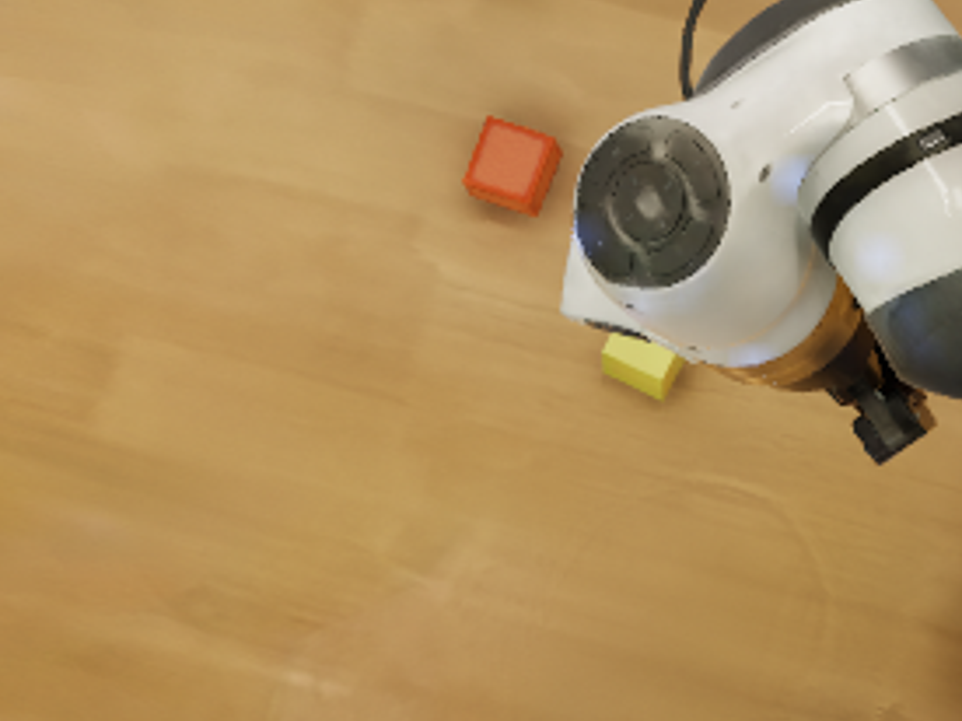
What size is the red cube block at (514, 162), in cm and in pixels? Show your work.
Real size ≈ 4.3 cm
Opposite edges: (498, 206), (528, 126)
Size in pixels = sqrt((528 - 498)^2 + (206 - 126)^2) = 85 px
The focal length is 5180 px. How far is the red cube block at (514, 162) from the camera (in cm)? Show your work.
Depth = focal length * real size / size in pixels = 5180 * 4.3 / 85 = 262.0 cm
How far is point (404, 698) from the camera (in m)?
2.575
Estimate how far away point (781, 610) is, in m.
2.559
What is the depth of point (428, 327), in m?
2.616
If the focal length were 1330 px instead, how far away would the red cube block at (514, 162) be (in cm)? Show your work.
Depth = focal length * real size / size in pixels = 1330 * 4.3 / 85 = 67.3 cm
